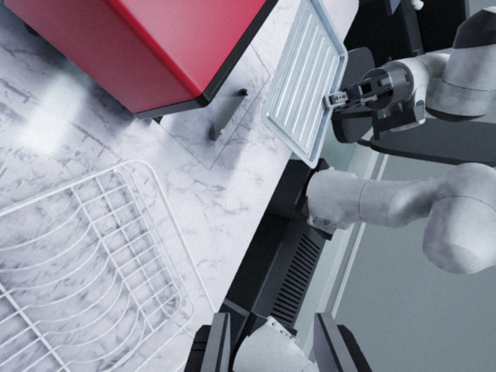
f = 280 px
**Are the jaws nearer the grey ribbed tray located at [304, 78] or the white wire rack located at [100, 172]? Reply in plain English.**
Of the white wire rack located at [100, 172] and the grey ribbed tray located at [304, 78], the fingertips are closer to the white wire rack.

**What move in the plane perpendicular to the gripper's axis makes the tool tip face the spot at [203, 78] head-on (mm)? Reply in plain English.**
The in-plane displacement between the gripper axis and the spot at [203, 78] amounts to 59 millimeters left and 146 millimeters up.

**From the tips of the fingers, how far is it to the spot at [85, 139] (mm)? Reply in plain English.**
Straight-line range from the fingertips to the spot at [85, 139]: 371 millimeters.

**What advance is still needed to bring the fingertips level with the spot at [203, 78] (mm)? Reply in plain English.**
Counting only the direction the gripper points, the spot at [203, 78] is ahead of the jaw tips by 183 millimeters.

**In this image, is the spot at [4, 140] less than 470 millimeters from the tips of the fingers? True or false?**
True.

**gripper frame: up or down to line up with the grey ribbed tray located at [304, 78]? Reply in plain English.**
For pointing at the grey ribbed tray located at [304, 78], the required vertical shift in the gripper's frame is up.

